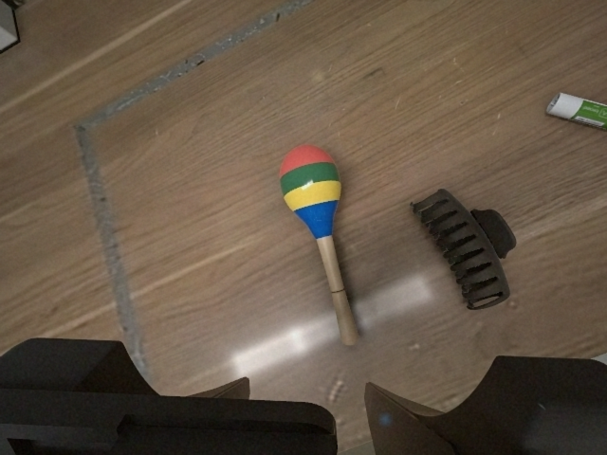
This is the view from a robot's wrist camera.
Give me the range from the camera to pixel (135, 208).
Close to 341 millimeters.

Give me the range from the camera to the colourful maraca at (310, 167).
Close to 245 millimeters.

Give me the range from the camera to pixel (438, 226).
Close to 245 millimeters.

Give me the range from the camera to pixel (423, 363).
Close to 252 millimeters.

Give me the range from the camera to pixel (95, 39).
Close to 406 millimeters.

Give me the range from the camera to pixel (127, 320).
Close to 316 millimeters.

